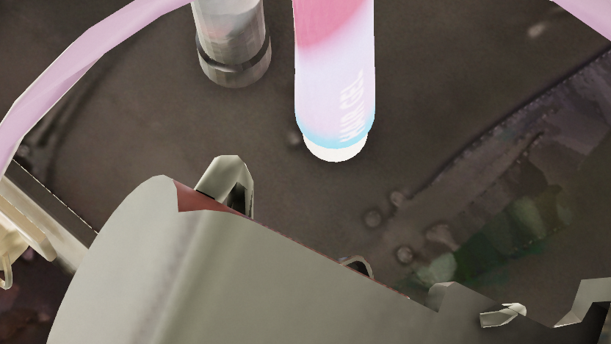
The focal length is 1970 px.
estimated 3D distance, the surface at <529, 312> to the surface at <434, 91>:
86 millimeters
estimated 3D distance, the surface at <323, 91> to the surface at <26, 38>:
142 millimeters
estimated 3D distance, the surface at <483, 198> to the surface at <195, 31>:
119 millimeters
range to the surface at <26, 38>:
708 millimeters
